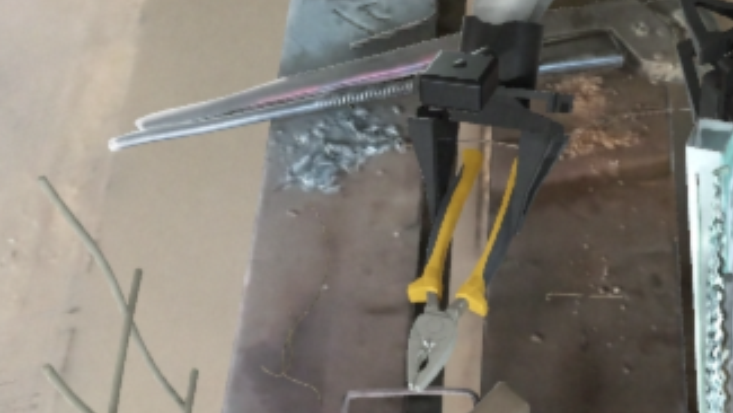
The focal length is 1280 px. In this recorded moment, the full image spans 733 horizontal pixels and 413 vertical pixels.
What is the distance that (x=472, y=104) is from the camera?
806mm

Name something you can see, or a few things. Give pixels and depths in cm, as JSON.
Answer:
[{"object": "wire cage", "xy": [709, 211], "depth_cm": 74.2}]

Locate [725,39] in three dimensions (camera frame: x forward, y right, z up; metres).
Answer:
(1.006, 0.276, 0.128)

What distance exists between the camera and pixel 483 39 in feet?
2.884

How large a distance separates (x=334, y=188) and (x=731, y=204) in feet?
1.668

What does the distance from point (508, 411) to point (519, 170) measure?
197 mm

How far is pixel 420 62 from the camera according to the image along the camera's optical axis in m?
1.246

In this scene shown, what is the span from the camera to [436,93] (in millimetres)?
812

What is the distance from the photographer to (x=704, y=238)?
2.492 feet

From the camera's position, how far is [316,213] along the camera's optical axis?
116.9 cm

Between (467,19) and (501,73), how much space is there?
0.046 m

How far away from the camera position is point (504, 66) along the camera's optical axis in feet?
2.878

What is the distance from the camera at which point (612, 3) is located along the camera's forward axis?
124.0cm

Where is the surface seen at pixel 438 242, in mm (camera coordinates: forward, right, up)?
(904, 51, -26)
